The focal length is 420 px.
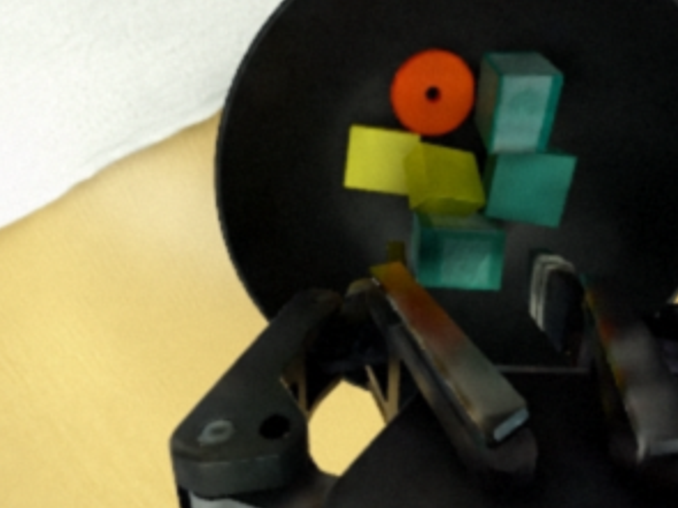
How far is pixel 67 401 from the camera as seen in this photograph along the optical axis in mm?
286

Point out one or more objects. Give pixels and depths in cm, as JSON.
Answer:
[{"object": "thick yellow block", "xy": [456, 180], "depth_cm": 17.1}, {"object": "teal-green block", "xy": [522, 120], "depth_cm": 15.0}, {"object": "orange ring block", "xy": [460, 81], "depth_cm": 16.9}, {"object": "plain green block", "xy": [525, 194], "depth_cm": 17.0}]

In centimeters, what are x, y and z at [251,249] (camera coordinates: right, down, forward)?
(-3.3, -0.3, 16.6)

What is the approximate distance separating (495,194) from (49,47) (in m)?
0.214

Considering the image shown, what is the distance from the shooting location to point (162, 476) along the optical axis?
305 mm

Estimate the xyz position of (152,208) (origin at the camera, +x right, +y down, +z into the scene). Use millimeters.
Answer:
(-97, -26, 225)

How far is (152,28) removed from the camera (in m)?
0.186

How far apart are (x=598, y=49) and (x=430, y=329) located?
5.28 inches

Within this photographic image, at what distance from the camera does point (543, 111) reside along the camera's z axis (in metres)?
0.146

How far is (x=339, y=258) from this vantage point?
0.687 feet

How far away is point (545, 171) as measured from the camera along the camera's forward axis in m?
0.165

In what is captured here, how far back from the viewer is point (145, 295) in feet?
0.812

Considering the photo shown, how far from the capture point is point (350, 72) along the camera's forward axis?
178 millimetres

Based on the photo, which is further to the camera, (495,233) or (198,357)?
(198,357)

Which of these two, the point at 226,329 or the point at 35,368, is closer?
the point at 226,329

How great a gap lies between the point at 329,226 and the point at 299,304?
0.095 meters

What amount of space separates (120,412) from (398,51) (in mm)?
272
